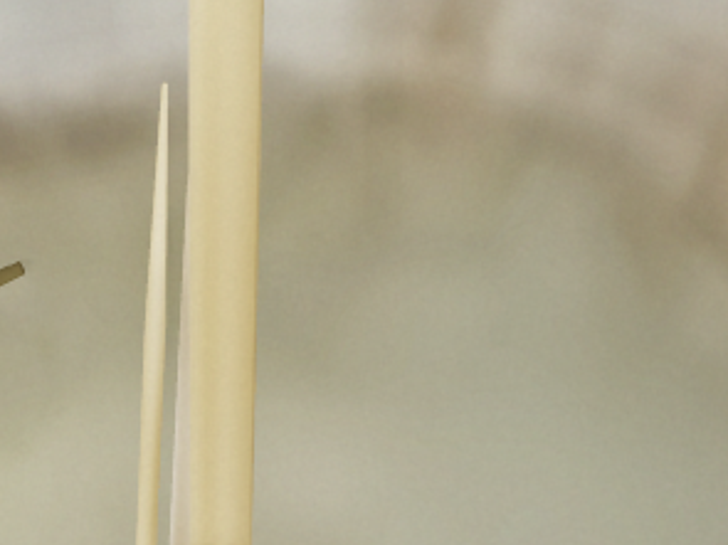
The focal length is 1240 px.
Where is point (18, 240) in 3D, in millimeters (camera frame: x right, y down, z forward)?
(-51, -5, 181)

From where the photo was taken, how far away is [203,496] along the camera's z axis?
3.61 inches

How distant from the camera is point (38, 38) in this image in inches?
6.42

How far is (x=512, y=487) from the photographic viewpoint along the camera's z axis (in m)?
0.218

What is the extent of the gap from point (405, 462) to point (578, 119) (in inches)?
2.59

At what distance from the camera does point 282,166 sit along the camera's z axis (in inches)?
7.10

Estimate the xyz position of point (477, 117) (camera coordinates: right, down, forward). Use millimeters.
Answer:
(16, -22, 181)

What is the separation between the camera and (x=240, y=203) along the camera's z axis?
0.080m

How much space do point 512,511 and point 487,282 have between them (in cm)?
4.6

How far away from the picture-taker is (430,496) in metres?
0.217

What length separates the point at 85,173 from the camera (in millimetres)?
176

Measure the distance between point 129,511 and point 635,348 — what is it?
88 millimetres

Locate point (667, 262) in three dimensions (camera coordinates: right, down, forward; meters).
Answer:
(0.046, -0.002, 0.198)

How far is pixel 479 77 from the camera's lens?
177 millimetres

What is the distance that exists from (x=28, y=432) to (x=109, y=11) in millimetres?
77

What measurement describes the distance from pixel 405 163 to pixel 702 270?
0.051 m

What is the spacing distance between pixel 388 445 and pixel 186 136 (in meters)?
0.066

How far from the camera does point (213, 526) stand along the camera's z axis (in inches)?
3.67
